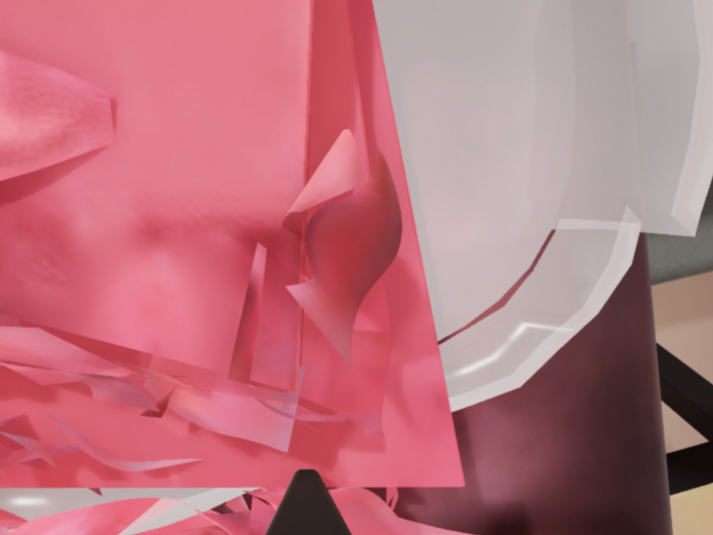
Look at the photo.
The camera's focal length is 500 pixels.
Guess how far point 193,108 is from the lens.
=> 2.9 inches.
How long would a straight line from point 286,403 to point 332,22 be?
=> 2.6 inches.
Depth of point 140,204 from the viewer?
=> 2.9 inches.
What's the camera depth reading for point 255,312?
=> 3.0 inches.
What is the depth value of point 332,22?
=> 3.5 inches.
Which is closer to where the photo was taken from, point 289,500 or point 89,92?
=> Point 89,92.
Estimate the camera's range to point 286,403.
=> 3.4 inches.
